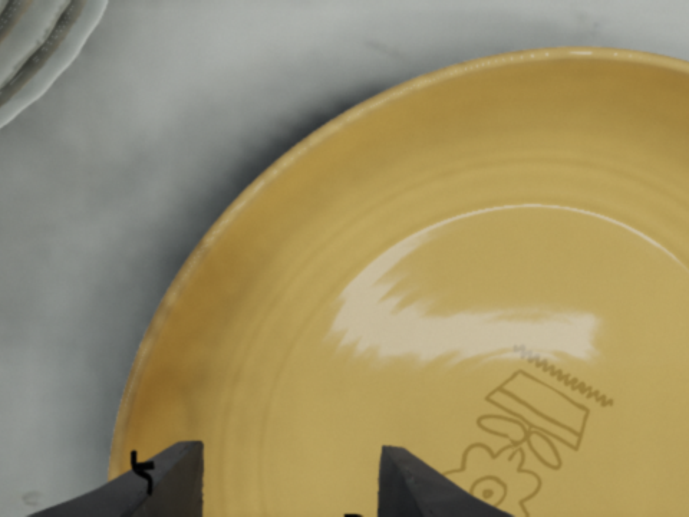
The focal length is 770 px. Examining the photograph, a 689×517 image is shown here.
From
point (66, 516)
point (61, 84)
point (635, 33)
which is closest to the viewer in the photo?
point (66, 516)

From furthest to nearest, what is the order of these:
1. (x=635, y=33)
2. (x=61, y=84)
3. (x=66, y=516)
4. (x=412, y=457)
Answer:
(x=635, y=33)
(x=61, y=84)
(x=412, y=457)
(x=66, y=516)

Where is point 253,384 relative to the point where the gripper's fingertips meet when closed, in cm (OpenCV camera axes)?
(-1.2, 0.3, 6.4)

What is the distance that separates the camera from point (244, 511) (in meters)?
0.19

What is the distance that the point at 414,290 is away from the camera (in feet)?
0.61

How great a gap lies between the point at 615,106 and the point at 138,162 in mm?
112

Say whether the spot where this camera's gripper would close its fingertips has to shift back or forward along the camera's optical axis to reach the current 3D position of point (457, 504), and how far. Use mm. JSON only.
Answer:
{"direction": "back", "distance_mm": 38}

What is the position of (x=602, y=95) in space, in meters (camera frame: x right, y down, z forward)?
(0.057, -0.036, 0.174)

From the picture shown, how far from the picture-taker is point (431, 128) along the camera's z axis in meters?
0.17

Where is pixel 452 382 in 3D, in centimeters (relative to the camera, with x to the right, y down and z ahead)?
(2.7, 3.1, 19.4)

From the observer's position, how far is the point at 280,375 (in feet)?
0.61

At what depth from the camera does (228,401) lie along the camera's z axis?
0.594 ft

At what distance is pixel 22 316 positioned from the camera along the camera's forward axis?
18.6cm

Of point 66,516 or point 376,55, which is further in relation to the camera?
point 376,55

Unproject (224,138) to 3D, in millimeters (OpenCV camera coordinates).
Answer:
(-29, -29, 188)

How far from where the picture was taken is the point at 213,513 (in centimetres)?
18.5

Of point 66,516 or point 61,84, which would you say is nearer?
point 66,516

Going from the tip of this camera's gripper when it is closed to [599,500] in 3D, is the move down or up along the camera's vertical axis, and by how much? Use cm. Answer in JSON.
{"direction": "down", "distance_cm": 3.7}

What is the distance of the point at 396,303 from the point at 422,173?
0.03 m

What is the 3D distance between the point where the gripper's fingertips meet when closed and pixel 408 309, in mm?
75

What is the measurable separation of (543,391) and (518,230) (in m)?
0.04

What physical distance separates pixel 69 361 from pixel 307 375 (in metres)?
0.06

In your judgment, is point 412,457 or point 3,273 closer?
point 412,457

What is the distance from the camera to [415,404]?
19.3cm

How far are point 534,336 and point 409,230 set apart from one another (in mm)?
43

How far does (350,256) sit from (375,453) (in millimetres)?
51

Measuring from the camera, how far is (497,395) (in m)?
0.20
